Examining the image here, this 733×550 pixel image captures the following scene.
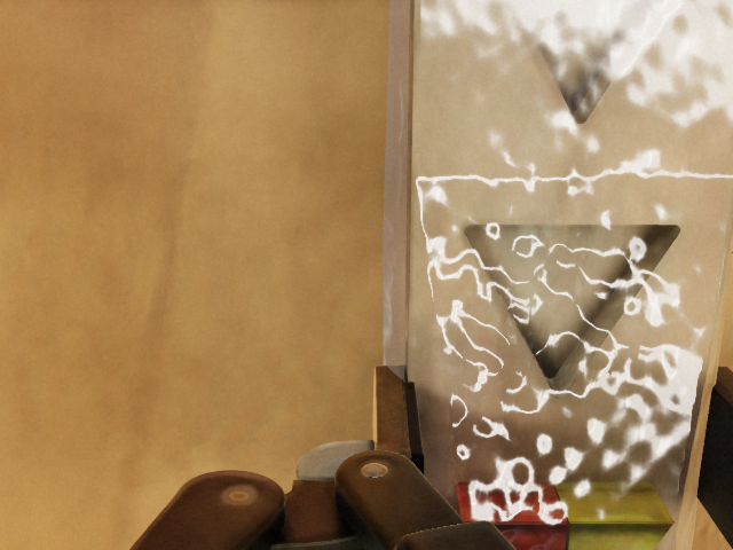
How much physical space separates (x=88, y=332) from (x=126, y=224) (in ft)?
0.09

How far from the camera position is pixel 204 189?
19.5 centimetres

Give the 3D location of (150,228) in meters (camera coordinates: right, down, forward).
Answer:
(-0.049, -0.010, 0.198)

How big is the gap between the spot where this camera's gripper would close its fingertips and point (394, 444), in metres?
0.05

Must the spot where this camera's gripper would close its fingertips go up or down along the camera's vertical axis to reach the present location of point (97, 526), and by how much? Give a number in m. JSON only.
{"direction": "down", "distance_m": 0.039}

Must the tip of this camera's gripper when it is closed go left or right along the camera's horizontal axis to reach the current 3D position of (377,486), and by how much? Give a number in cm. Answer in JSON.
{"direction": "left", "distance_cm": 3.3}

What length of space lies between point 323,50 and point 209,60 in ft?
0.08

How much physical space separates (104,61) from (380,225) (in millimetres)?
69

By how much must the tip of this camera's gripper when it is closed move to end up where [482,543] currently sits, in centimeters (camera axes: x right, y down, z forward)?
(-2.1, 0.5, -7.3)

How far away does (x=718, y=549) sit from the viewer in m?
0.23

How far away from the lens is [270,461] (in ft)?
0.71

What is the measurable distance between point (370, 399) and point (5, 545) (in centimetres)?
10.1

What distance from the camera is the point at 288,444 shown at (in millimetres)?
216

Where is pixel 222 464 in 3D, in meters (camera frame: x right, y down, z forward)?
(-0.036, 0.047, 0.217)

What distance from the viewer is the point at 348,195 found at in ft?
0.65

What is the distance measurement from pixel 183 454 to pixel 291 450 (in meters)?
0.03

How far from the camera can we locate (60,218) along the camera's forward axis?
0.20 m

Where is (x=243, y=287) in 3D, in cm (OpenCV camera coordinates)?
(-2.8, 0.3, 20.3)

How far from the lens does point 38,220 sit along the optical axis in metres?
0.20

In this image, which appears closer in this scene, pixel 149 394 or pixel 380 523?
pixel 380 523

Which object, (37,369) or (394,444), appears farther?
(37,369)

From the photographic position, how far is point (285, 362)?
8.22 inches

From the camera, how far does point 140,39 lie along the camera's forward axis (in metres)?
0.18

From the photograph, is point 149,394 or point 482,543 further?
point 149,394

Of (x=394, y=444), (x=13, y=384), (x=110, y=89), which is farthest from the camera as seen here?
(x=13, y=384)

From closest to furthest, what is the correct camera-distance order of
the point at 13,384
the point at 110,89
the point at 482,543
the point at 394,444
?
the point at 482,543, the point at 394,444, the point at 110,89, the point at 13,384
